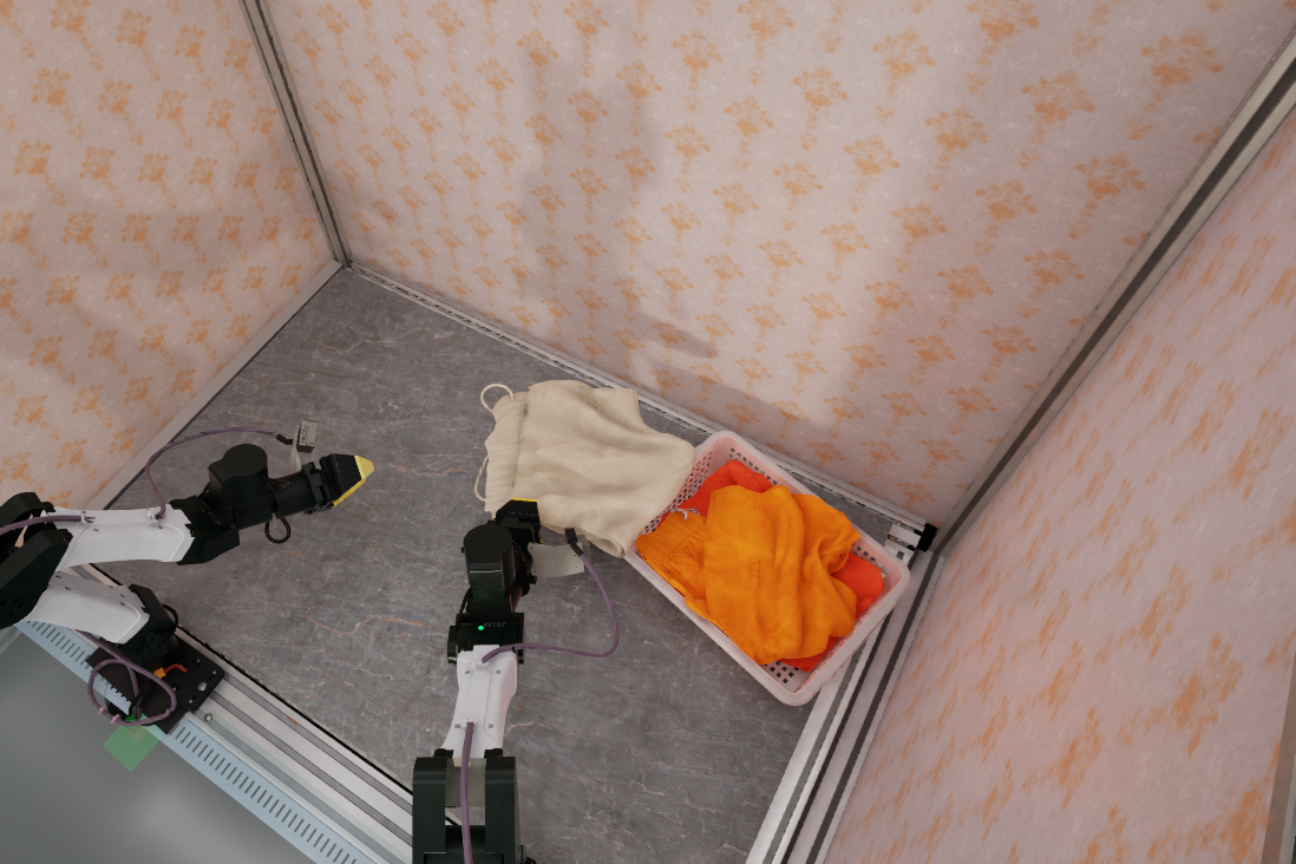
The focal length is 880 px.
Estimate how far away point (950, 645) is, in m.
1.006
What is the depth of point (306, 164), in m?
1.554
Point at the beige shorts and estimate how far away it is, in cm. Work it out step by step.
Position in the image: (597, 443)
Edge pixels: (491, 433), (680, 489)
Apparent size = √((680 - 491)² + (489 - 433)²) = 197 px
True size ≈ 28.8 cm
Distance from the camera = focal length × true size / apparent size = 880 × 28.8 / 197 = 128.6 cm
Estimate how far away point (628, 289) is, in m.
1.361
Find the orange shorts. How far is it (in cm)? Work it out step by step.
Position in the image: (715, 565)
Edge pixels: (710, 500), (836, 636)
Apparent size = √((836 - 710)² + (636 - 500)²) = 185 px
True size ≈ 25.0 cm
Distance from the camera = focal length × true size / apparent size = 880 × 25.0 / 185 = 118.9 cm
